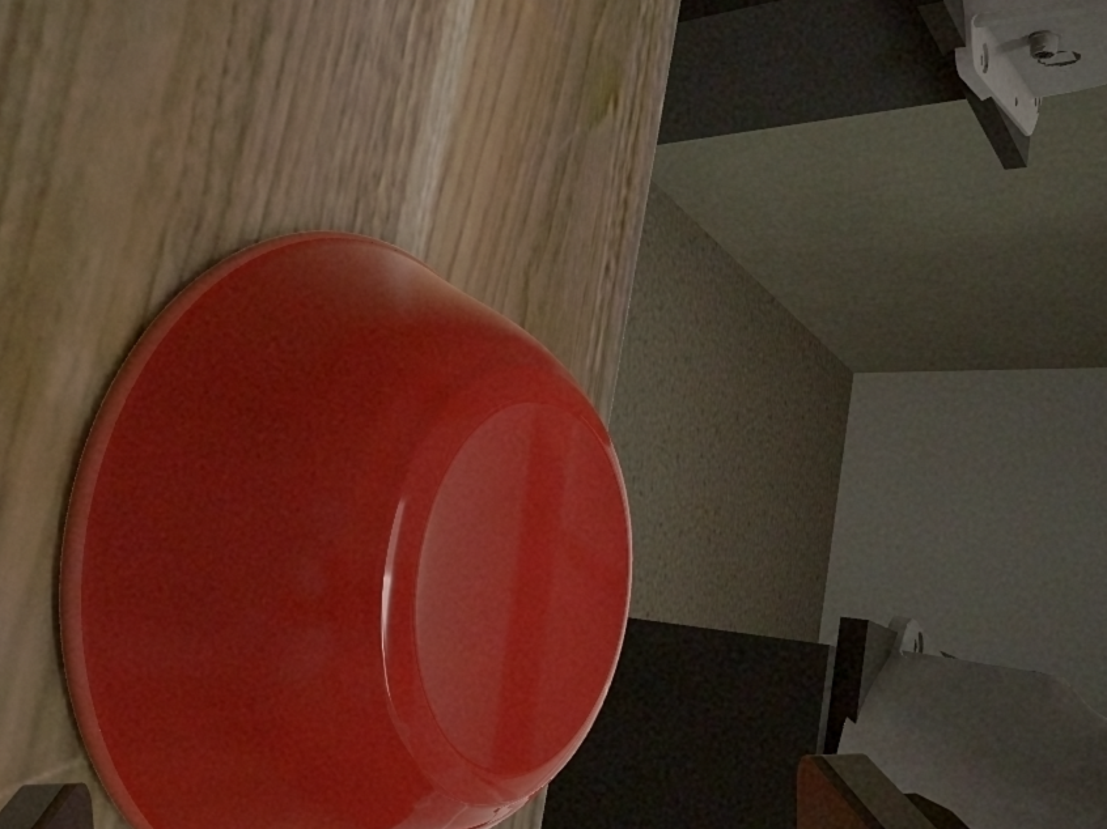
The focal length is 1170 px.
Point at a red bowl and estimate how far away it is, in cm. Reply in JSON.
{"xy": [284, 522], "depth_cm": 21.9}
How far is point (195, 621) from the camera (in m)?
0.221
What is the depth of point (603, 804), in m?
0.614
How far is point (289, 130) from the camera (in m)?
0.272
